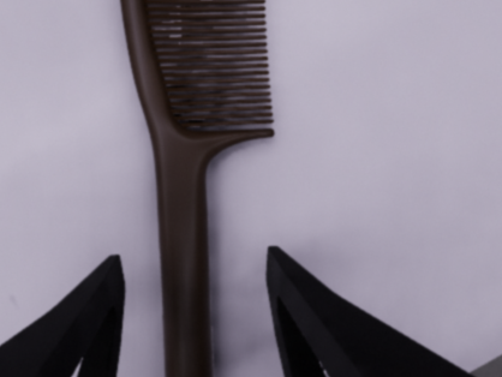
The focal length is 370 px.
by how far is the spot at pixel 233,346 above or below the gripper axis in the wrist cam image
A rough figure will do.
Answer:
Go 5 centimeters down.
What's the approach-axis offset to the spot at pixel 67,282 from the fingertips? A rough figure will do.
Answer:
About 2 centimeters along the axis.
hmm, the spot at pixel 233,346... left of my hand or right?
Answer:
It's right for the spot at pixel 233,346.
Work out whether, in its camera frame, the gripper shifts up or down to point straight at the spot at pixel 67,282.
Answer:
Down.
